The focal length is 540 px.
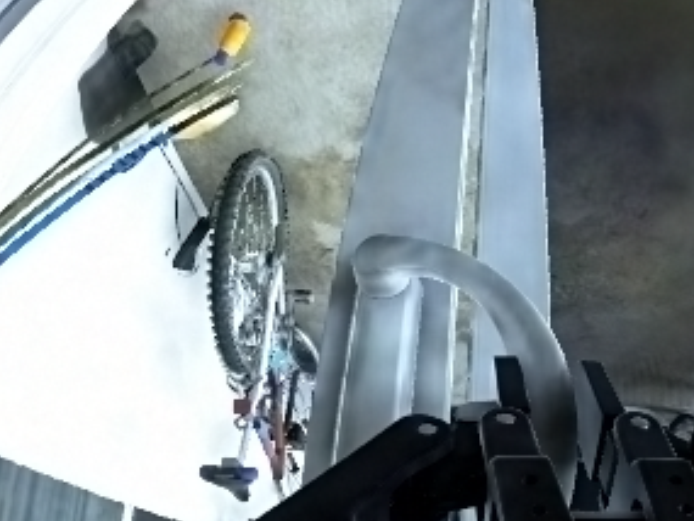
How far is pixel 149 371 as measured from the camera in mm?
1562

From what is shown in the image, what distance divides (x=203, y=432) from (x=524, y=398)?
6.373 ft

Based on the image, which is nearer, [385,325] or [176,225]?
[385,325]

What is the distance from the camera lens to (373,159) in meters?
0.283

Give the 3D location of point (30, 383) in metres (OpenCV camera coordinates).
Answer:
(-0.721, 0.225, 1.055)

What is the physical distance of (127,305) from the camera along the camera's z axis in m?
1.460

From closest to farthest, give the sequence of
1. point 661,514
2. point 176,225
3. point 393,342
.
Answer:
point 661,514 < point 393,342 < point 176,225

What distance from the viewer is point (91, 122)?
4.127ft

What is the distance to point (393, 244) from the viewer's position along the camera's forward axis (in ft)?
0.691

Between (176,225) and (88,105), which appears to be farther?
(176,225)

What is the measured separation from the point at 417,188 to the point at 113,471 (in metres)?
1.394

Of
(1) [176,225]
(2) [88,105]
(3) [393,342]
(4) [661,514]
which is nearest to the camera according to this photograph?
(4) [661,514]

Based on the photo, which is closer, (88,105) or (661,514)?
(661,514)

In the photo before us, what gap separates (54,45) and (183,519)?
159.4 cm

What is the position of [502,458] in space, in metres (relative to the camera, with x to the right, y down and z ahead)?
(0.029, 0.037, 0.093)

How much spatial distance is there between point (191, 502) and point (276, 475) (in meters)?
0.344

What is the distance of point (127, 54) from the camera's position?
130.2 cm

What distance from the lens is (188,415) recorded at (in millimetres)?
1789

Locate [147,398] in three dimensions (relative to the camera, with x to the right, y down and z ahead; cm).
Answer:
(-62.0, 38.2, 153.8)

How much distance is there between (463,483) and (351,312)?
0.414ft

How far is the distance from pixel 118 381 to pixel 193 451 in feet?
1.771

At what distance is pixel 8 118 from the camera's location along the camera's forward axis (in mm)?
517

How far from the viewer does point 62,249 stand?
1182mm
